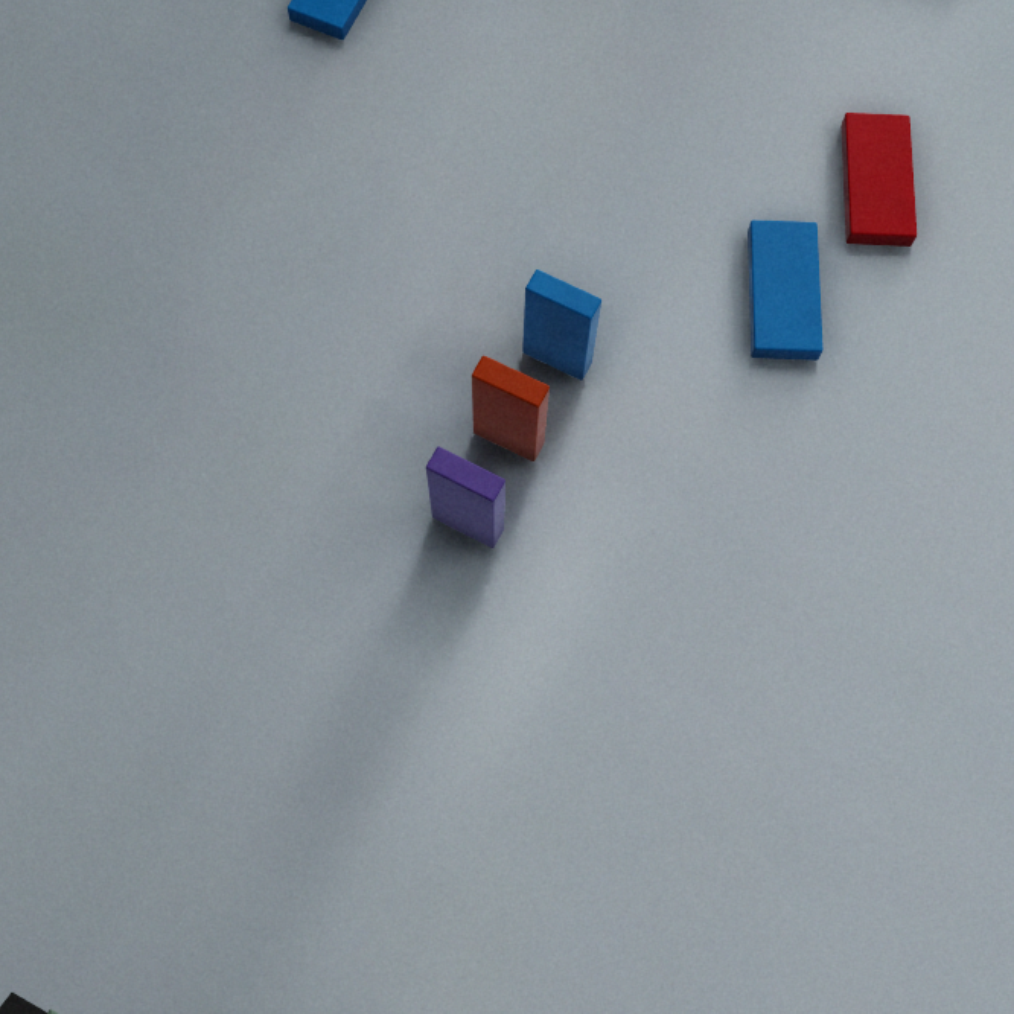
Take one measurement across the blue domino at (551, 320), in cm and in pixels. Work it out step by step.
True size ≈ 2.4 cm
Edges: (524, 308), (595, 341)
Size in pixels = √((595 - 524)² + (341 - 308)²) = 78 px
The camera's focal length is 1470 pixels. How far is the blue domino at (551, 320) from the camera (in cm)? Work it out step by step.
Distance from the camera = focal length · true size / size in pixels = 1470 · 2.4 / 78 = 45.2 cm
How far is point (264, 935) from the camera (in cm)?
38.6
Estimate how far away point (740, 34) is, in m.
0.49
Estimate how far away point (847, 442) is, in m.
0.44
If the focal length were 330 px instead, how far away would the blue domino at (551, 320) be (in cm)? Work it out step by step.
Distance from the camera = focal length · true size / size in pixels = 330 · 2.4 / 78 = 10.2 cm
